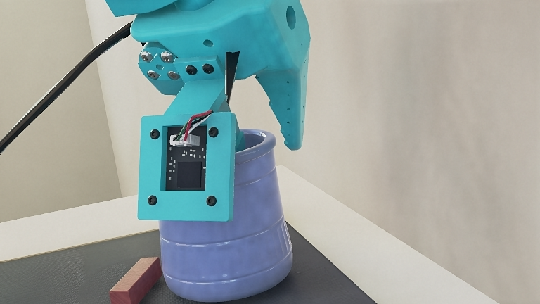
<question>Give an estimate of the distance between the red block at (x=150, y=270) and the spot at pixel (x=256, y=74).</question>
<answer>0.137 m</answer>
<question>Give me the depth of the red block at (x=150, y=270).</question>
<answer>0.414 m</answer>
<question>If I'm looking through this camera, how far away is the spot at pixel (x=72, y=7)?</question>
<answer>2.252 m</answer>
<question>Is it the case that the spot at pixel (x=225, y=104) is closer to the camera than the spot at pixel (x=132, y=81)?</question>
<answer>yes</answer>
<question>What's the distance from my viewpoint to the spot at pixel (x=256, y=74)?</question>
<answer>0.336 m</answer>
<question>In terms of depth, which comes first from the camera: the spot at pixel (x=247, y=119) or the spot at pixel (x=265, y=171)?</question>
<answer>the spot at pixel (x=265, y=171)</answer>
<question>what is distance of the spot at pixel (x=283, y=114) to the camera</question>
<answer>0.360 m</answer>
<question>Let me check the distance from the spot at pixel (x=72, y=7) to the spot at pixel (x=283, y=114).</question>
<answer>2.020 m</answer>
